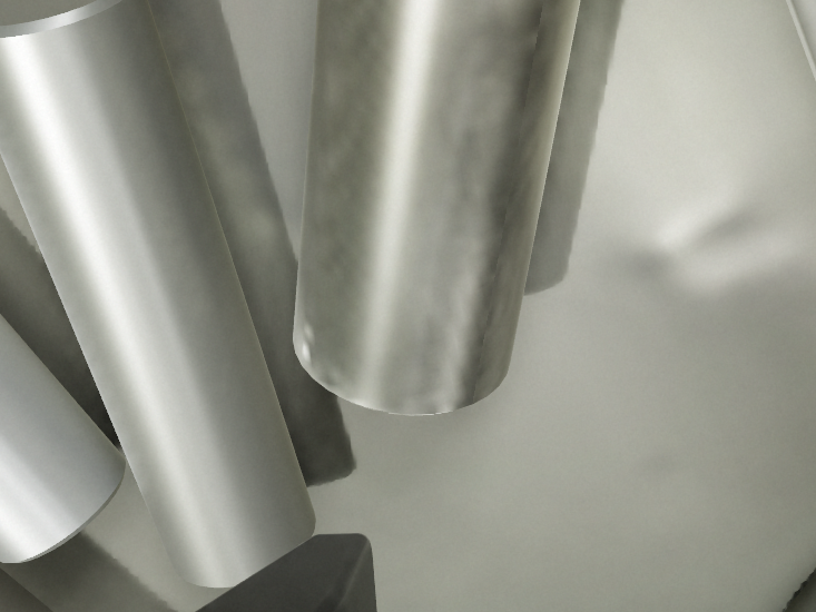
1. If the hand keeps moving straight where it points, how far until the fingertips are level with point [454, 529] in inches?
5.8
2. Left of the end effector or right of it, where's point [454, 529]?
left
